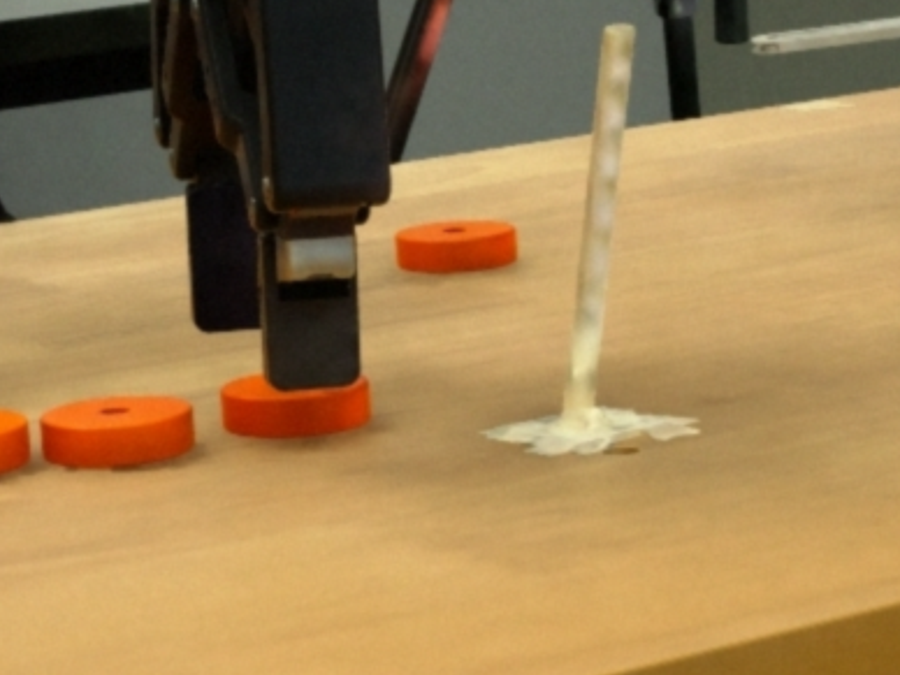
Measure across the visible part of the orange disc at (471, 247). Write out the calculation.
Actual size ≈ 3.6 cm
Opposite edges: (397, 247), (517, 247)
Size in the image = 517 - 397 = 120 px
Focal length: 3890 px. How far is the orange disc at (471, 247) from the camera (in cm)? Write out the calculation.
Distance = focal length * actual size / size in the image = 3890 * 3.6 / 120 = 116.7 cm
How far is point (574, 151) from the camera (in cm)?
141.0
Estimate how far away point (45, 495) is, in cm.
89.9
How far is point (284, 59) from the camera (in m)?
0.869
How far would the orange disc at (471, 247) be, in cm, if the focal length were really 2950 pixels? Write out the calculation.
Distance = focal length * actual size / size in the image = 2950 * 3.6 / 120 = 88.5 cm
